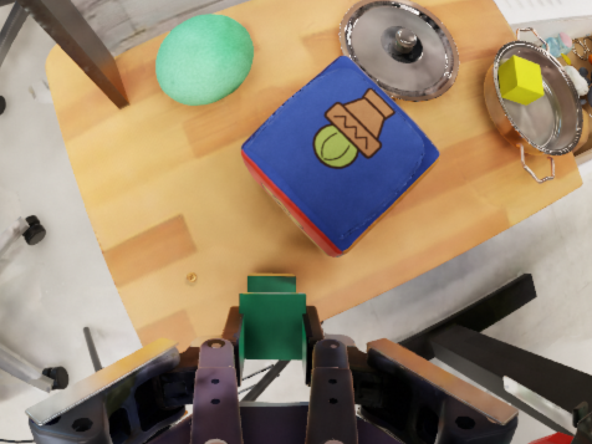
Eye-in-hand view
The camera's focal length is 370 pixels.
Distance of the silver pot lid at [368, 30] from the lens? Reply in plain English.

The silver pot lid at [368, 30] is at a depth of 26.6 centimetres.

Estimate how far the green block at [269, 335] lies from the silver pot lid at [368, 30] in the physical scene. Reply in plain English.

The estimated distance from the green block at [269, 335] to the silver pot lid at [368, 30] is 23.9 centimetres.

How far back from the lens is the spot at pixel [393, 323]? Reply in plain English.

From the lens, the spot at pixel [393, 323] is about 83.0 centimetres away.

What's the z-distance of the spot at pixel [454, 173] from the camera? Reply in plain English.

The distance from the camera to the spot at pixel [454, 173] comes out to 26.5 centimetres.

